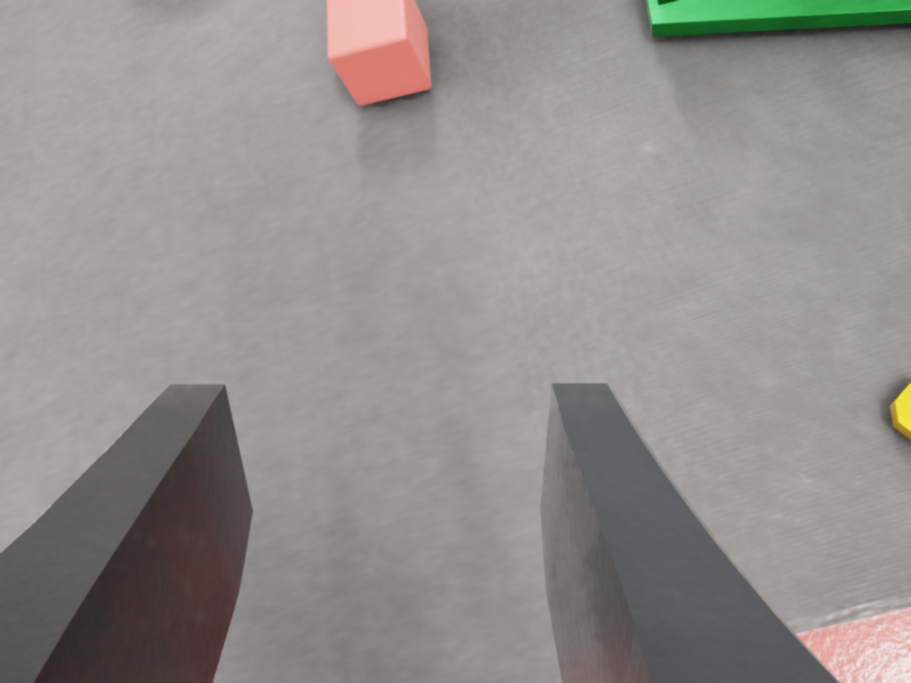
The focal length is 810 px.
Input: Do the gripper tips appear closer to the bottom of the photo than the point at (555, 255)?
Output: yes
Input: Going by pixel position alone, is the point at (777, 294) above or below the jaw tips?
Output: above
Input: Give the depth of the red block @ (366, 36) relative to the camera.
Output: about 0.337 metres
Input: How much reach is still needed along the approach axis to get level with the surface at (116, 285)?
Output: about 0.254 metres
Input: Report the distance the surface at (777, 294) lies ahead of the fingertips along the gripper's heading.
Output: about 0.180 metres
